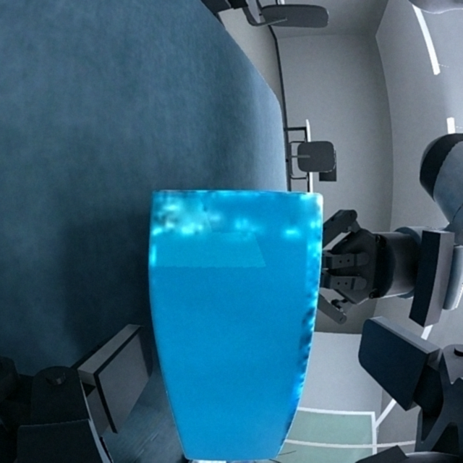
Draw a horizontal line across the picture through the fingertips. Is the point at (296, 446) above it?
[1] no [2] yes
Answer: [1] no
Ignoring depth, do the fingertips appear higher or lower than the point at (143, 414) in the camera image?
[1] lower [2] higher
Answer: [2] higher
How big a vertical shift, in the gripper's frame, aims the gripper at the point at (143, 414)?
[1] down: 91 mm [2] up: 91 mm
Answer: [1] down: 91 mm
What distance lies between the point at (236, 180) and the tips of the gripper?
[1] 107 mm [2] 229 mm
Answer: [2] 229 mm
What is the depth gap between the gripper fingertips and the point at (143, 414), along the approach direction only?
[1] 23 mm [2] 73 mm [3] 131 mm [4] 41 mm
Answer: [4] 41 mm
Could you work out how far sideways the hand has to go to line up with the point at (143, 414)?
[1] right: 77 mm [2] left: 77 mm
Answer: [2] left: 77 mm
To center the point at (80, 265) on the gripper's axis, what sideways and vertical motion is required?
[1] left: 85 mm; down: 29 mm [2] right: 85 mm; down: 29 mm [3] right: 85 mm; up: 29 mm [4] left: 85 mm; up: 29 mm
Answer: [4] left: 85 mm; up: 29 mm
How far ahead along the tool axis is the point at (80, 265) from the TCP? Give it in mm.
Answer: 10 mm.
